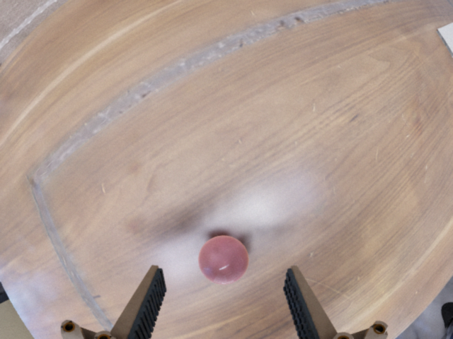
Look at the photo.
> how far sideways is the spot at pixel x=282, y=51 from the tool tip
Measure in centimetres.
Probably 6.0 cm to the right.
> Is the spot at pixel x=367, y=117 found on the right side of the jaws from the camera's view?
Yes.
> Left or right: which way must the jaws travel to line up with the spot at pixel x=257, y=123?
The spot at pixel x=257, y=123? right.
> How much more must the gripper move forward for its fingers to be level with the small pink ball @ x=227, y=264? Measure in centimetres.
Around 1.4 cm to go.
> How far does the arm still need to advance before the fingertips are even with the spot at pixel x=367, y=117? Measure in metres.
Looks like 0.088 m.
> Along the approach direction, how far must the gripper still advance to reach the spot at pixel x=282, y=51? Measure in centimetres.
Close to 10.6 cm.
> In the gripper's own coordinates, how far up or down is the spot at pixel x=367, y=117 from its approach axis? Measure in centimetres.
Move the gripper 10.8 cm up.
